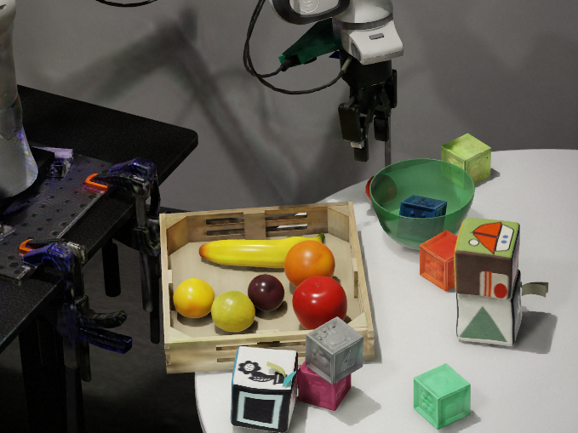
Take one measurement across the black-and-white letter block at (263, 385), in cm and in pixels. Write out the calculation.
True size ≈ 10.6 cm
Endpoints: (260, 429), (267, 348)
Size in the image = √((267 - 260)² + (429 - 348)²) = 81 px
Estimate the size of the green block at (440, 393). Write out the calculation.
True size ≈ 7.5 cm
Endpoints: (430, 370), (454, 422)
Size in the image = √((454 - 430)² + (422 - 370)²) = 57 px
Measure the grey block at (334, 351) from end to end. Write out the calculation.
True size ≈ 7.3 cm
Endpoints: (320, 326), (348, 375)
Size in the image = √((348 - 320)² + (375 - 326)²) = 56 px
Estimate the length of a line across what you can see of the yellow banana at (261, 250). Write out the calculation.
True size ≈ 3.9 cm
Endpoints: (261, 240), (263, 266)
Size in the image = √((263 - 261)² + (266 - 240)²) = 26 px
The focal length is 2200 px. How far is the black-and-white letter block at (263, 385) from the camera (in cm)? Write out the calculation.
Distance = focal length × true size / size in the image = 2200 × 10.6 / 81 = 287.9 cm
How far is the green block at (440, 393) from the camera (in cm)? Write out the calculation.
Distance = focal length × true size / size in the image = 2200 × 7.5 / 57 = 289.5 cm
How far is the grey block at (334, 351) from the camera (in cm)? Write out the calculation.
Distance = focal length × true size / size in the image = 2200 × 7.3 / 56 = 286.8 cm
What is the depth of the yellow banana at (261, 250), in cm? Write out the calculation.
Distance = focal length × true size / size in the image = 2200 × 3.9 / 26 = 330.0 cm
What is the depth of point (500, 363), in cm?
296.9
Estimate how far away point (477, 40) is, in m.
4.079
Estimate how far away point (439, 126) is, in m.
4.215
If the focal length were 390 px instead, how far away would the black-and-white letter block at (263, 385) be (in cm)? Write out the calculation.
Distance = focal length × true size / size in the image = 390 × 10.6 / 81 = 51.0 cm
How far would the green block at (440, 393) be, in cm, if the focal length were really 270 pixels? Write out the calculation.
Distance = focal length × true size / size in the image = 270 × 7.5 / 57 = 35.5 cm
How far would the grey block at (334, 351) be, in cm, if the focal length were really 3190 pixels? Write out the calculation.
Distance = focal length × true size / size in the image = 3190 × 7.3 / 56 = 415.8 cm
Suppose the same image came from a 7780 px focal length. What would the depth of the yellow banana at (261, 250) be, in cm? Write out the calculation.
Distance = focal length × true size / size in the image = 7780 × 3.9 / 26 = 1167.0 cm
